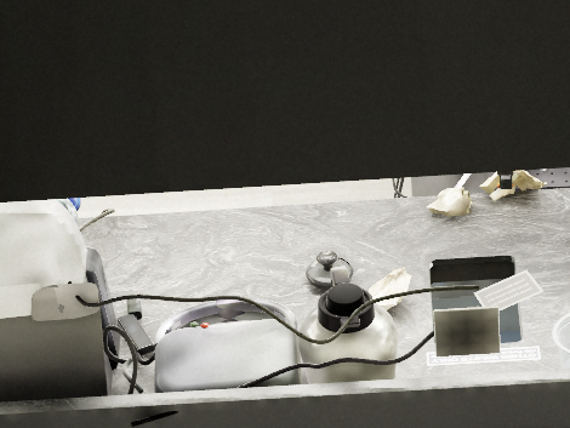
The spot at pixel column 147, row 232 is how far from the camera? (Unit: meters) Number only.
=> 4.99
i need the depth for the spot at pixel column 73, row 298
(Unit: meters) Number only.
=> 4.40
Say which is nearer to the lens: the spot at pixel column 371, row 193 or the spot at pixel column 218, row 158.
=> spot at pixel column 218, row 158
